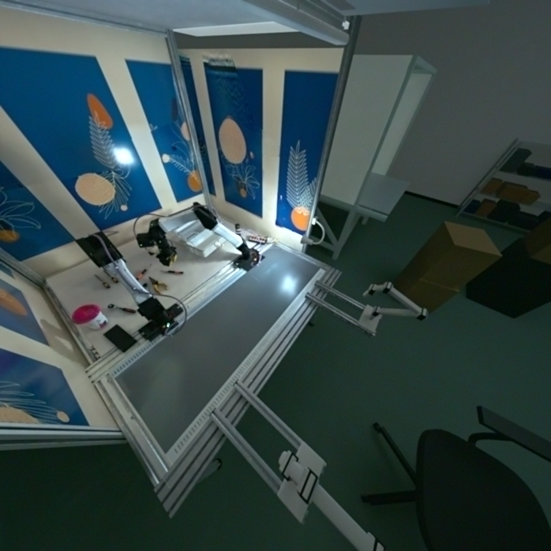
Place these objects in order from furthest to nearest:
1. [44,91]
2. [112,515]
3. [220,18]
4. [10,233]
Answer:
[112,515], [10,233], [44,91], [220,18]

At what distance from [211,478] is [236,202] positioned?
1.86 meters

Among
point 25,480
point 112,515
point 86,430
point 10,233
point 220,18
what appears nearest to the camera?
point 86,430

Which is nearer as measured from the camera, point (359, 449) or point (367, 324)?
point (367, 324)

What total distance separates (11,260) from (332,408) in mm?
2103

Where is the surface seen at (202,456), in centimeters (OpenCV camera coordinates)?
(-24.1, 59.8, 58.3)

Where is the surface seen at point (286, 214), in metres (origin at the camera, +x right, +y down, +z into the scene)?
(0.072, -0.416, 1.209)

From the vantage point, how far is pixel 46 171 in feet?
2.85

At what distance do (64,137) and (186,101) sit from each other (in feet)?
2.30

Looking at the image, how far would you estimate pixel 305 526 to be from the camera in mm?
968

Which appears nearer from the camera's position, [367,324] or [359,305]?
[367,324]

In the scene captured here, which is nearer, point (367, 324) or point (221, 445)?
point (221, 445)

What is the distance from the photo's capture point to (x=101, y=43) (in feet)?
2.71

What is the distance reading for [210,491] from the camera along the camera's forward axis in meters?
1.03

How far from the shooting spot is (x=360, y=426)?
4.147ft

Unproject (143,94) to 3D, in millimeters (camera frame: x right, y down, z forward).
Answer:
(-752, -1033, 1012)

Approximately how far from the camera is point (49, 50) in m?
0.74

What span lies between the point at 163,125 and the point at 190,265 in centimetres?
92.3

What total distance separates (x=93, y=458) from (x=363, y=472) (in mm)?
1680

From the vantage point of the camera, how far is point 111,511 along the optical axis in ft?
3.17

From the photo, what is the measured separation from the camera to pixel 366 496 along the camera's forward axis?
3.325ft

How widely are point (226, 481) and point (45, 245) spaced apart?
5.622 ft

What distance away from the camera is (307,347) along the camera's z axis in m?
1.62
